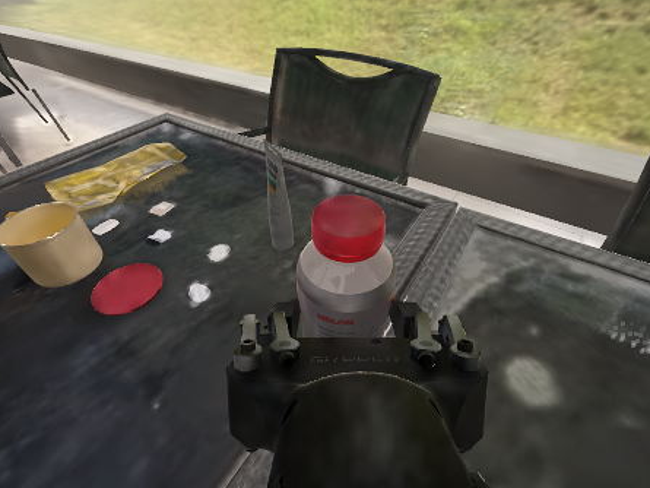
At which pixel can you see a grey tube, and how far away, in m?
[276,230], 0.474 m

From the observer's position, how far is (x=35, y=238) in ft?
1.537

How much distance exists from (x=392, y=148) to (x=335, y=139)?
18.1cm

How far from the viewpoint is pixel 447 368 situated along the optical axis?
0.114 m

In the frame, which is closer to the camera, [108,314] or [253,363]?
[253,363]

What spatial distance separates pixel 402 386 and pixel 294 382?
0.037m

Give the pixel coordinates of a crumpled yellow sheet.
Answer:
(130, 167)

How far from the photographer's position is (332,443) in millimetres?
65

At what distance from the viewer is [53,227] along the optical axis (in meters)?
0.479

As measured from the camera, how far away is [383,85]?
31.95 inches

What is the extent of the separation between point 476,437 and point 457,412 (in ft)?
0.067

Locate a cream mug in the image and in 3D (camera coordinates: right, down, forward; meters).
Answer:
(44, 243), at (-0.346, -0.002, 0.405)

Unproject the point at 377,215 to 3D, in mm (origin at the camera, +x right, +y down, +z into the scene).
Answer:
(27, -15, 167)

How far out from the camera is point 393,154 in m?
0.819

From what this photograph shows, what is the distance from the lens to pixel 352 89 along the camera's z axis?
868mm

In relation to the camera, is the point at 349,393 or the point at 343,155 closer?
the point at 349,393

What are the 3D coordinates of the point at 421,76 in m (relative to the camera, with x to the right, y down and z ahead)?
(0.218, -0.378, 0.740)

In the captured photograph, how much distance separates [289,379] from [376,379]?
35 millimetres

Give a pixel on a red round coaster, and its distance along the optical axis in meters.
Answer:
[108, 297], 0.436 meters

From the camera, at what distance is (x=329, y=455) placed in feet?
0.205

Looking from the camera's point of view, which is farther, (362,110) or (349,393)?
(362,110)
